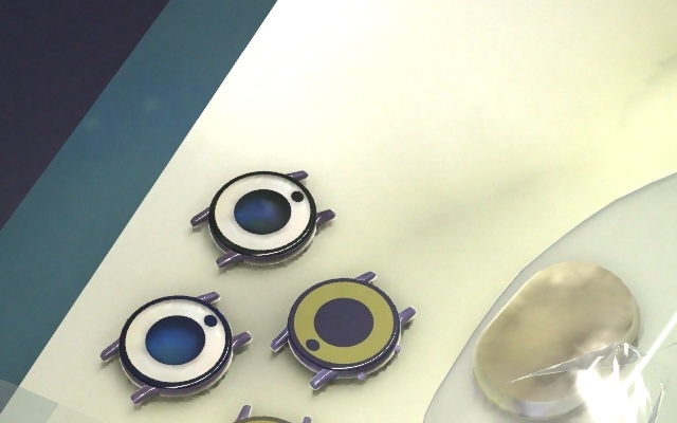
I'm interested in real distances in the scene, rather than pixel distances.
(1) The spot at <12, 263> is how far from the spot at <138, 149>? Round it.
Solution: About 8 centimeters apart.
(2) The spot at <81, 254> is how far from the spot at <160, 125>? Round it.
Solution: About 8 centimeters apart.
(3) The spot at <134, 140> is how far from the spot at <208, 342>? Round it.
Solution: About 13 centimeters apart.
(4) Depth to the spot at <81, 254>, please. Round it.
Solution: Looks like 90 centimeters.
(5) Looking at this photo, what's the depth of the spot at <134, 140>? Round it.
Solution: 94 centimeters from the camera.
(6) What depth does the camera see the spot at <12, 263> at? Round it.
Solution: Estimated at 90 centimeters.
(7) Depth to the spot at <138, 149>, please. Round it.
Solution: Roughly 94 centimeters from the viewpoint.
